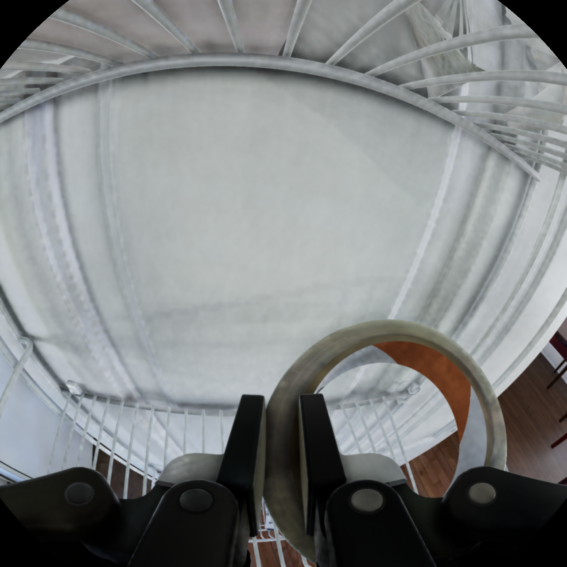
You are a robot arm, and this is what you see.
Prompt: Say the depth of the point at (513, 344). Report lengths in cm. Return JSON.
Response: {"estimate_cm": 20.8}

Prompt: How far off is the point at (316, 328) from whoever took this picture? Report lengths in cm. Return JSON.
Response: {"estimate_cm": 12.5}

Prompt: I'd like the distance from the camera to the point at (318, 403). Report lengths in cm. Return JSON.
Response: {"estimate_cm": 6.1}

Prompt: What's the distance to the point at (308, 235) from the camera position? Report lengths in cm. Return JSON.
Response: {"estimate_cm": 9.4}

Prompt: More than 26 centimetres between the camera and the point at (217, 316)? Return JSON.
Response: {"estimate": false}

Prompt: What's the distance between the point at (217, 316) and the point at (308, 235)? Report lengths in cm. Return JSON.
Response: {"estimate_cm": 5.6}

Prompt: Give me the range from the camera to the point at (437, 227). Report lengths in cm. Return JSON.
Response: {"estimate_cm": 10.4}

